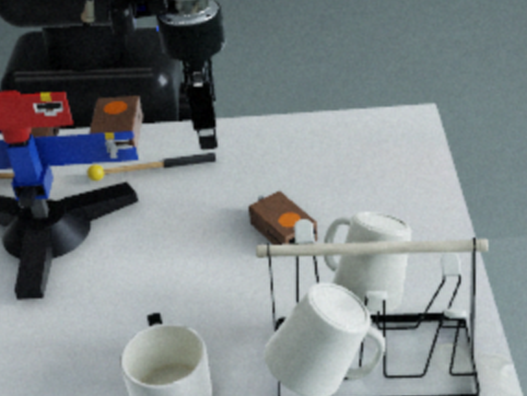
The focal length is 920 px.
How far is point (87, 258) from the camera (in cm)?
117.9
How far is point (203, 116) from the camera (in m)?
1.062
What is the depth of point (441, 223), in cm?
120.1
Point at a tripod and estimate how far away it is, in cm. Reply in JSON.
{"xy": [46, 238], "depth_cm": 116.3}
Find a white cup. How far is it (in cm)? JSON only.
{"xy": [181, 367], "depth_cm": 102.3}
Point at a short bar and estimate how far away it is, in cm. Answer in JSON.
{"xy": [11, 118], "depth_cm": 107.7}
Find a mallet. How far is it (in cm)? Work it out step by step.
Pixel: (185, 161)
Endpoints: (86, 173), (215, 160)
Apparent size = √((215 − 86)² + (173 − 160)²) = 130 px
True size ≈ 18.0 cm
Distance = focal length × true size / apparent size = 920 × 18.0 / 130 = 127.4 cm
